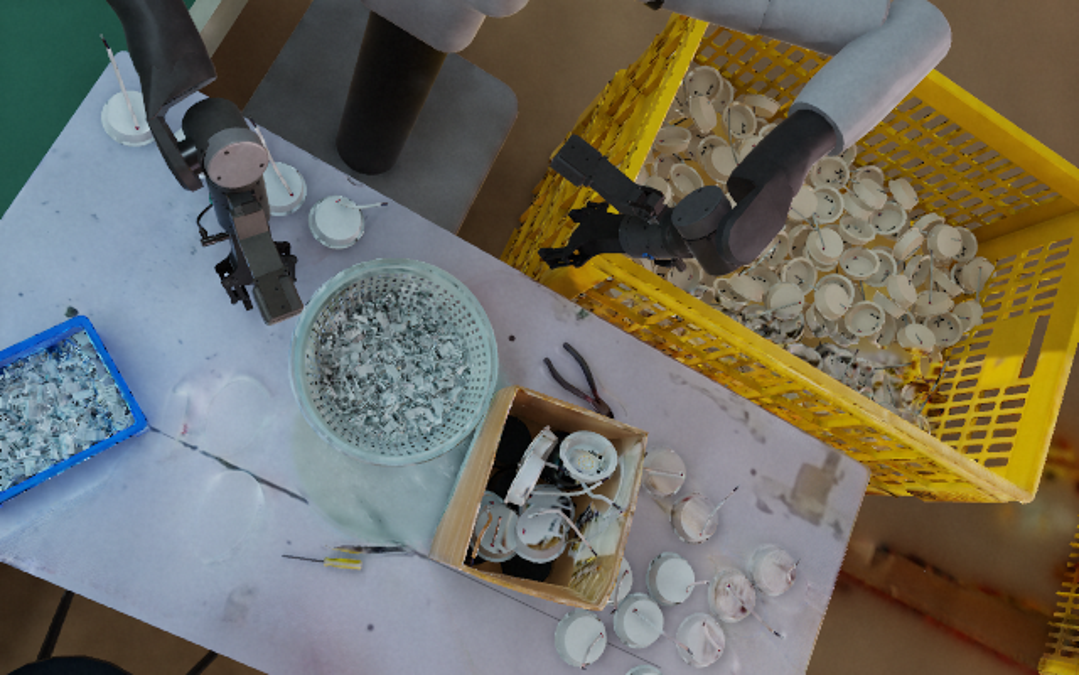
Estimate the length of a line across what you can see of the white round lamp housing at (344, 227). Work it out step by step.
Real size ~ 6.5 cm
Opposite edges: (342, 247), (349, 199)
Size in pixels = sqrt((349 - 342)**2 + (247 - 199)**2) = 49 px
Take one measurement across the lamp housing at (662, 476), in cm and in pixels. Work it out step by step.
Real size ~ 7.1 cm
Opposite edges: (660, 497), (666, 447)
Size in pixels = sqrt((666 - 660)**2 + (497 - 447)**2) = 50 px
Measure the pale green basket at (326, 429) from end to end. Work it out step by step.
Real size ~ 25.7 cm
Opposite edges: (392, 258), (392, 467)
Size in pixels = 467 - 258 = 209 px
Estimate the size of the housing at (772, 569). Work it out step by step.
Real size ~ 7.1 cm
Opposite edges: (759, 592), (784, 550)
Size in pixels = sqrt((784 - 759)**2 + (592 - 550)**2) = 49 px
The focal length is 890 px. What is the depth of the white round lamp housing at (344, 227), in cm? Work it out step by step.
Distance = focal length * real size / size in pixels = 890 * 6.5 / 49 = 118.1 cm
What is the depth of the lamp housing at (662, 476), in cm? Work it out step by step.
Distance = focal length * real size / size in pixels = 890 * 7.1 / 50 = 126.4 cm
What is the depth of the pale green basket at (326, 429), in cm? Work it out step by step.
Distance = focal length * real size / size in pixels = 890 * 25.7 / 209 = 109.4 cm
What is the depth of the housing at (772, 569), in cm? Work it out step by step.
Distance = focal length * real size / size in pixels = 890 * 7.1 / 49 = 129.0 cm
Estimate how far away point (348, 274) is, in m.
1.092
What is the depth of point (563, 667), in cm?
118.4
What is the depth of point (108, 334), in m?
1.078
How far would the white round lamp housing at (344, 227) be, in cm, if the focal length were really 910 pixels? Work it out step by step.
Distance = focal length * real size / size in pixels = 910 * 6.5 / 49 = 120.7 cm
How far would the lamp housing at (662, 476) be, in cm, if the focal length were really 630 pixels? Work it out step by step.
Distance = focal length * real size / size in pixels = 630 * 7.1 / 50 = 89.5 cm
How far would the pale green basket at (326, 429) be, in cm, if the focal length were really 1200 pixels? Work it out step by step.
Distance = focal length * real size / size in pixels = 1200 * 25.7 / 209 = 147.6 cm
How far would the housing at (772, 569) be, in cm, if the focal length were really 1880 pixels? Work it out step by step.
Distance = focal length * real size / size in pixels = 1880 * 7.1 / 49 = 272.4 cm
